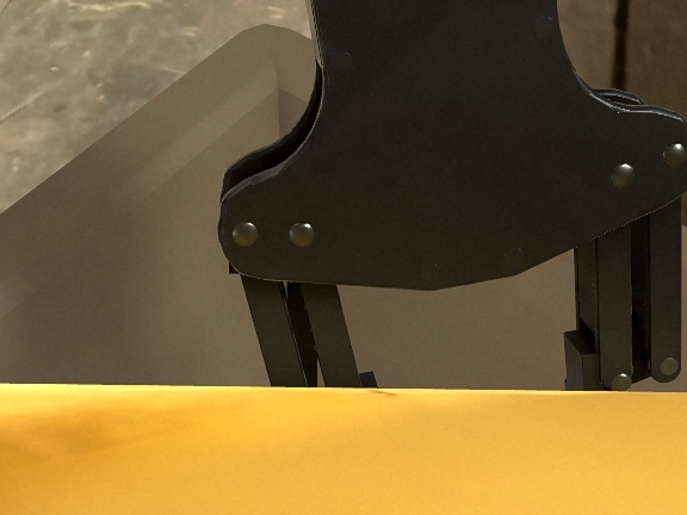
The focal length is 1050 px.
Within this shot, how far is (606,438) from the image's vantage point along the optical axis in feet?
0.517

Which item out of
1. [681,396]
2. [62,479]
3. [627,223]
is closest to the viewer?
[62,479]

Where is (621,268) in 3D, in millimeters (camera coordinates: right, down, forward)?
(54, 2, 202)

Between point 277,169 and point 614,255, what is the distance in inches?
2.67

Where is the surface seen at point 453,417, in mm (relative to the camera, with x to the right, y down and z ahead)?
(17, 24, 159)

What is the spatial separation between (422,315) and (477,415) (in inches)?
7.77

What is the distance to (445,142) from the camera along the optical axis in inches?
7.34

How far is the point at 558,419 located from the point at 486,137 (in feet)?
0.176

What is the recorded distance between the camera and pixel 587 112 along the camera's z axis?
7.37 inches

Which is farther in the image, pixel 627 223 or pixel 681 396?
pixel 627 223

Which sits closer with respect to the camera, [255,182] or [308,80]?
[255,182]

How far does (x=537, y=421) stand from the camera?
0.524 feet

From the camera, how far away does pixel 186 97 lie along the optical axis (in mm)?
339

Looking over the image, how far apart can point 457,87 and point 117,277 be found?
160 mm

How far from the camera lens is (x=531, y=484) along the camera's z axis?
0.484 feet

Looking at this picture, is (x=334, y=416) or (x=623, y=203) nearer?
(x=334, y=416)

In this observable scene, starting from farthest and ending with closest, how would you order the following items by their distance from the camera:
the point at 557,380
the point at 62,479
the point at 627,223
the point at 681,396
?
1. the point at 557,380
2. the point at 627,223
3. the point at 681,396
4. the point at 62,479

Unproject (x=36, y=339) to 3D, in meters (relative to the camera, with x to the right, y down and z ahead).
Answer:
(-0.085, 0.023, 0.294)

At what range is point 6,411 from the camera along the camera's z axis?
15.1 cm

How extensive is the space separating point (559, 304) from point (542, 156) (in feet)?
0.500

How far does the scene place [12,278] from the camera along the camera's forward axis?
0.941 feet

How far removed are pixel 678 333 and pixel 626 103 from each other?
47mm

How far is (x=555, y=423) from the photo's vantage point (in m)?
0.160
